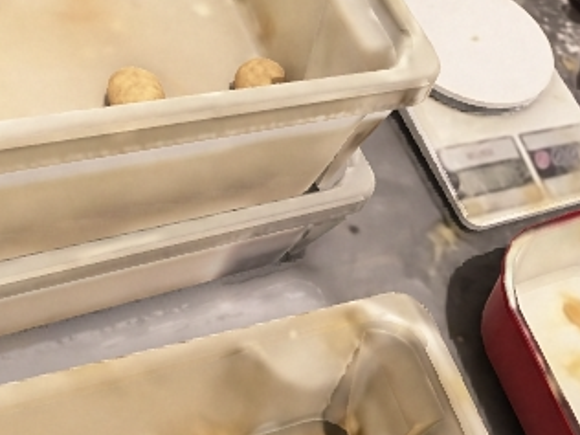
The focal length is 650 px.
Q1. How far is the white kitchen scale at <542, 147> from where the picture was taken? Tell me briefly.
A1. Somewhere near 48.2 cm.

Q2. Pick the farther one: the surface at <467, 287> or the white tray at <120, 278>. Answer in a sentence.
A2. That's the surface at <467, 287>.

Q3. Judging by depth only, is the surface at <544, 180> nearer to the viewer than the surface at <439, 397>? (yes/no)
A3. no

